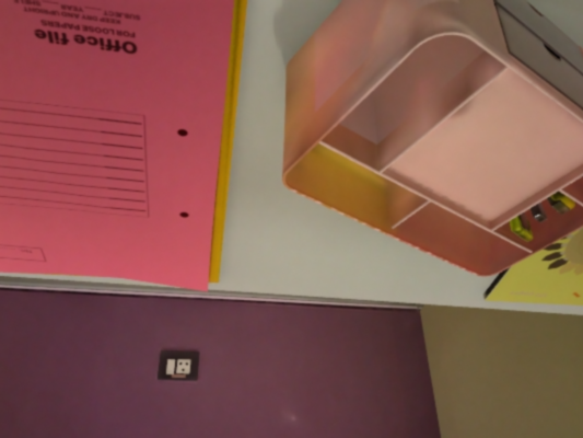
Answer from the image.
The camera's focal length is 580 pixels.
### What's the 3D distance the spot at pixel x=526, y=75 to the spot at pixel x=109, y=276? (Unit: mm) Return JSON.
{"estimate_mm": 438}

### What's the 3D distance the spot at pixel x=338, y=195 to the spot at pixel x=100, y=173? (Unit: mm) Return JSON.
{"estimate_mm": 200}

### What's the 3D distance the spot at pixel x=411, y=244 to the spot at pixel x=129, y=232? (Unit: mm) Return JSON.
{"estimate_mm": 259}

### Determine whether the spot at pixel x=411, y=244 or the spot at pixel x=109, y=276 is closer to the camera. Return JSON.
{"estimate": "spot at pixel x=411, y=244"}

